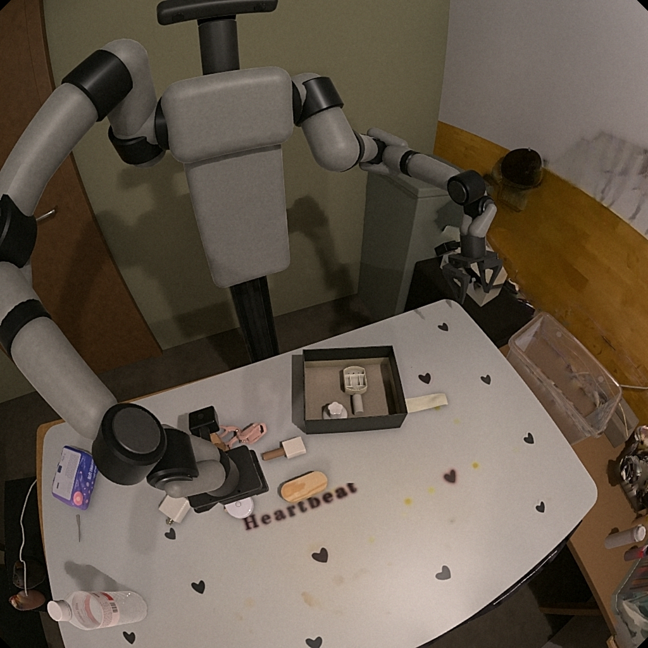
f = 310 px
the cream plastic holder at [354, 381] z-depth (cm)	65.9
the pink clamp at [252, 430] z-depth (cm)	54.8
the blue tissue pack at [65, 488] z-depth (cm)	41.2
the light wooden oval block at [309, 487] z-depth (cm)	49.7
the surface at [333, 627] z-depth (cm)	33.7
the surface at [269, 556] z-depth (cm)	42.6
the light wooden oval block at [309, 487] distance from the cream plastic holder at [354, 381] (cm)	24.9
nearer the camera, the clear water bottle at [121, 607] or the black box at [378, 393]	clear water bottle
